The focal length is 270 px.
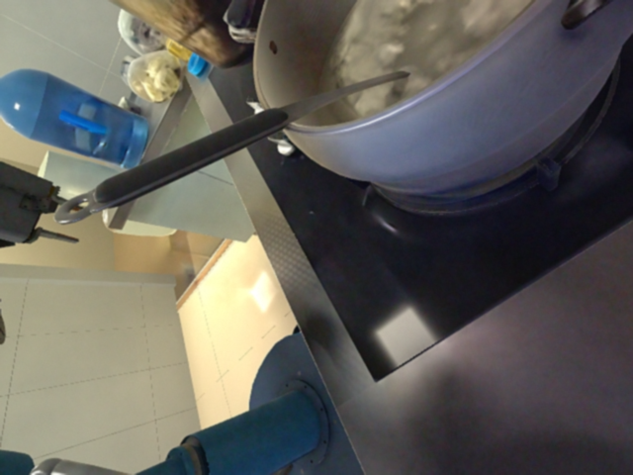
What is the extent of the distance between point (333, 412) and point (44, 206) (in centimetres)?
89.4

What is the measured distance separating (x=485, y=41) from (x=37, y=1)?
54.50 inches

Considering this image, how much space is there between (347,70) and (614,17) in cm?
17.4

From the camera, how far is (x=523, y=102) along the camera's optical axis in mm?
109

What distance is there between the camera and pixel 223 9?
0.340 m

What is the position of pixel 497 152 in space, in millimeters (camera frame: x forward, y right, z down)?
(155, 105, -49)

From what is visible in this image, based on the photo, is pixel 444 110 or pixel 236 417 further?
pixel 236 417

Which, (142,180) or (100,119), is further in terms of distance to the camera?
(100,119)

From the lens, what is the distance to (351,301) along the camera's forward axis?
29.0 centimetres

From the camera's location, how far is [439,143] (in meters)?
0.124

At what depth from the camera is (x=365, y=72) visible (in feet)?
0.718

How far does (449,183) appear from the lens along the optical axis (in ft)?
0.611

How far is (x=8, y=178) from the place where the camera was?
0.511 meters

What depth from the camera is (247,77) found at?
51.9 cm

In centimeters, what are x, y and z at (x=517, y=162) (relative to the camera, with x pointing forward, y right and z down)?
(17.0, 12.9, -4.8)

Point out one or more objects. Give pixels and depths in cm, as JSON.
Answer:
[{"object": "black pan support", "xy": [544, 165], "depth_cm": 17.2}, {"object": "blue water jug", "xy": [68, 116], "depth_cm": 71.7}, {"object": "ladle", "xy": [175, 162], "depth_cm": 13.4}]

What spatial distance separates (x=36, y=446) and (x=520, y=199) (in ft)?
6.507
